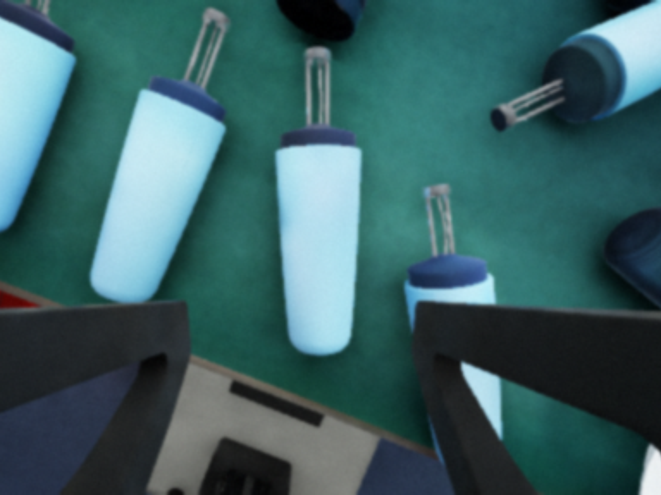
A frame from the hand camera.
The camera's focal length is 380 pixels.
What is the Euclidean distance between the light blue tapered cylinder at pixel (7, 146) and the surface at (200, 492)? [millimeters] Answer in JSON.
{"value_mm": 737}
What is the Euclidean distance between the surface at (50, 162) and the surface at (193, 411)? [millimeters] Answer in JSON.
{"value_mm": 711}
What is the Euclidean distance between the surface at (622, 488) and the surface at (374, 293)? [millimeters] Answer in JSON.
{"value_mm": 158}
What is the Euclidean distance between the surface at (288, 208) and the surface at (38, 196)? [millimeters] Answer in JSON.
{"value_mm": 125}
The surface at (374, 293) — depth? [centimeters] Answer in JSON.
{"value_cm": 18.4}
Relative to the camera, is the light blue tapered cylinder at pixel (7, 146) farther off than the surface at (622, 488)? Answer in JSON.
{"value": false}
